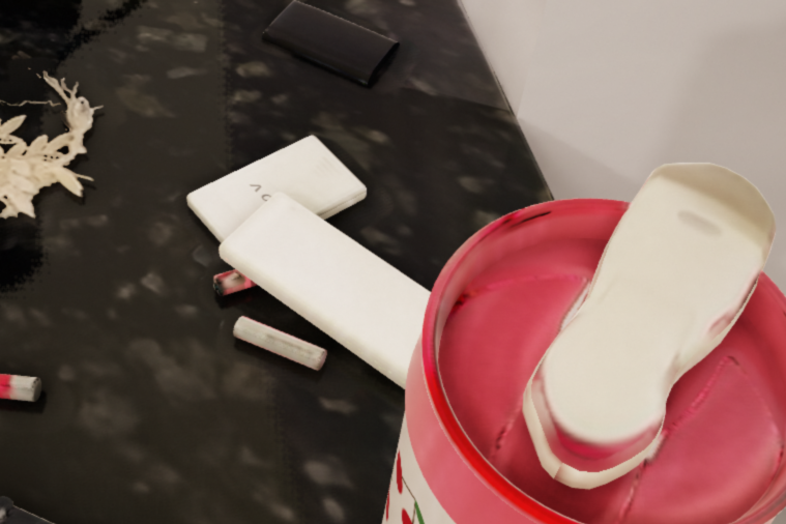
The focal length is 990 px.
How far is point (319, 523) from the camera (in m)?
0.413
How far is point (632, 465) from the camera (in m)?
0.199
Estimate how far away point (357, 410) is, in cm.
44.7
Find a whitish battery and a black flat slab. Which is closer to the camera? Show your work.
Whitish battery: pixel (295, 349), depth ≈ 44.9 cm
Black flat slab: pixel (298, 31), depth ≈ 57.8 cm
Depths: 44.9 < 57.8
Closer: whitish battery
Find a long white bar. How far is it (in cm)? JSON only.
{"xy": [296, 248], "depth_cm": 46.9}
